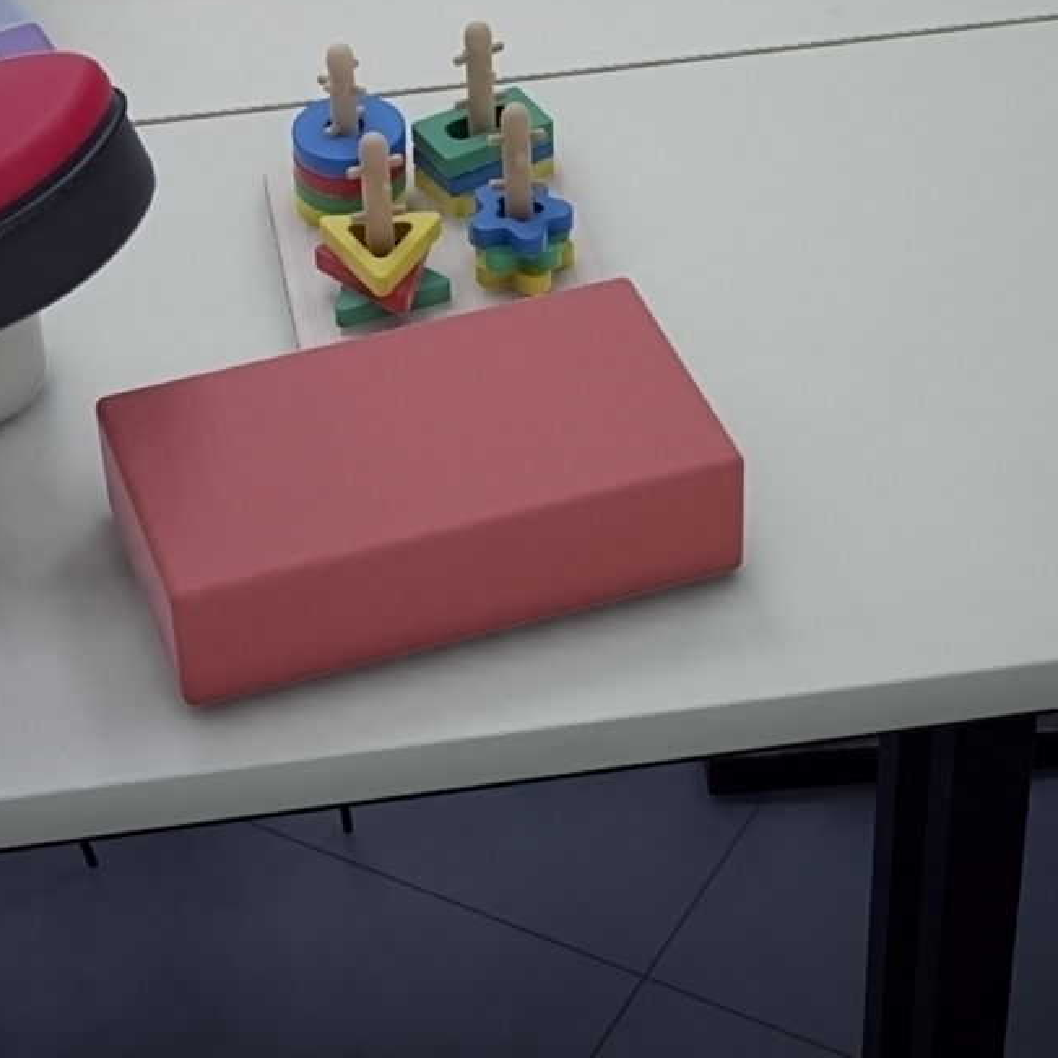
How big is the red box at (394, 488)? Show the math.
Physical size ≈ 20.4 cm
Edges: (128, 556), (711, 408)
Size in the image = √((711 - 128)² + (556 - 408)²) = 601 px
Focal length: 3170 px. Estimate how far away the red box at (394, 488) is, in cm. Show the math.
Depth = focal length × physical size / size in the image = 3170 × 20.4 / 601 = 107.6 cm
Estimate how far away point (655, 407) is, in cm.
108.6
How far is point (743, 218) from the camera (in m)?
1.26
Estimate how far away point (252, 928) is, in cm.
200.8
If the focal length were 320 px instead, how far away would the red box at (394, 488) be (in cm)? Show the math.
Depth = focal length × physical size / size in the image = 320 × 20.4 / 601 = 10.9 cm
